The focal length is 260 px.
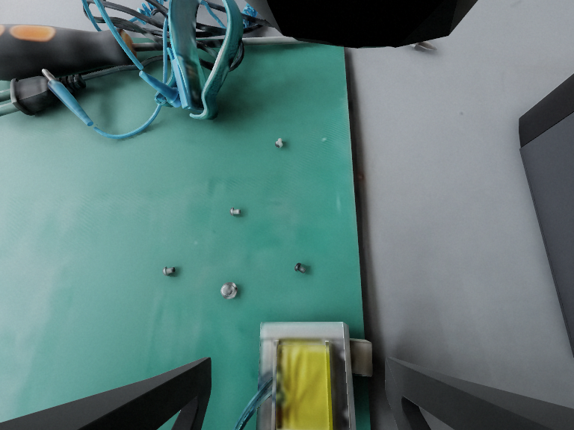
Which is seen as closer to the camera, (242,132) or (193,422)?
(193,422)

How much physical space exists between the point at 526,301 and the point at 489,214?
0.163ft

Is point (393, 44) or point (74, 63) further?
point (74, 63)

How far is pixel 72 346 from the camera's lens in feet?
0.424

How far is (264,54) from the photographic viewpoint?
194mm

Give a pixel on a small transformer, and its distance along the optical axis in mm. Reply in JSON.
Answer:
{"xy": [322, 388], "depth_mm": 90}

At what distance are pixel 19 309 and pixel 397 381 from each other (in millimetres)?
185

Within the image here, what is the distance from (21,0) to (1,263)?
0.235 m

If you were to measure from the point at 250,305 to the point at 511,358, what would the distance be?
13.4 cm

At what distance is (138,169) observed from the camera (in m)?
0.163

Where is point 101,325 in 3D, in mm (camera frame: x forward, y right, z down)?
(133, -96, 57)

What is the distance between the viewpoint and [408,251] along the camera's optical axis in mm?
147

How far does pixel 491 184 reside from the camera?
16.0cm

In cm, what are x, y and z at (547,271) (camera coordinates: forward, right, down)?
(14.2, 14.4, 3.1)

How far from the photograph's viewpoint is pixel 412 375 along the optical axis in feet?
0.263

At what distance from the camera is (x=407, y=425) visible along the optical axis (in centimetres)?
8.3

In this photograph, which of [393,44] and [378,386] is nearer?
[393,44]

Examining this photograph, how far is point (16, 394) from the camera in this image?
4.83 inches
